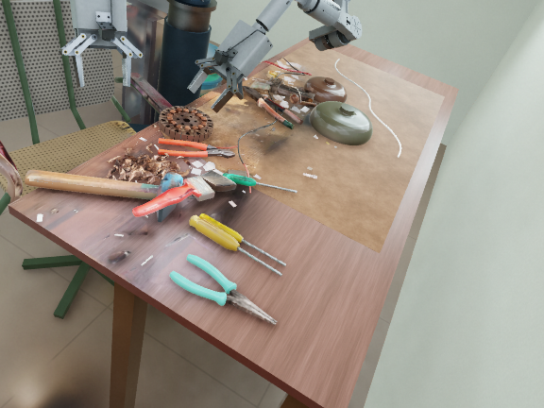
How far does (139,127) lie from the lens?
185.5cm

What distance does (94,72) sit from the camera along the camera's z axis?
1.363 m

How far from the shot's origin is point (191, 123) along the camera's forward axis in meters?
0.985

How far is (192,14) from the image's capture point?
1297mm

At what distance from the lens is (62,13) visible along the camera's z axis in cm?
119.9

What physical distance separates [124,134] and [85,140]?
12.8cm

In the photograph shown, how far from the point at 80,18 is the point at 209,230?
451 mm

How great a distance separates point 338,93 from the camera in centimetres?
129.9

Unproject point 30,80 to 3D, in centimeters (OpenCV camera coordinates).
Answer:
(-71.9, -36.7, 122.9)

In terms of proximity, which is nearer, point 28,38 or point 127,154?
point 127,154

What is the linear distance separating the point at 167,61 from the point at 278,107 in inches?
18.34

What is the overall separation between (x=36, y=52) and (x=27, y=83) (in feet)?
0.311

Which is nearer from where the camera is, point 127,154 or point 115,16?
point 115,16

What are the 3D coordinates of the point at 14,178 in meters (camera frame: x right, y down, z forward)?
(-0.562, -0.057, 0.899)

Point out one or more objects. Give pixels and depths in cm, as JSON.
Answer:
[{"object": "hammer", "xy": [120, 185], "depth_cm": 75.3}, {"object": "teal handled pliers", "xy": [201, 291], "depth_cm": 65.1}, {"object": "brown stator core", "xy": [197, 125], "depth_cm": 98.7}, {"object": "yellow handled screwdriver", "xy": [228, 241], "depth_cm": 73.5}, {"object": "red handled paint brush", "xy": [211, 182], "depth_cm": 81.5}, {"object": "green round cover", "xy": [358, 125], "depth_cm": 114.5}]

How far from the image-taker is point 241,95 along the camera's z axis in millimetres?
950

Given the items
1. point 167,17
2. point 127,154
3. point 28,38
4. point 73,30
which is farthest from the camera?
point 167,17

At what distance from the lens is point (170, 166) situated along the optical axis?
873mm
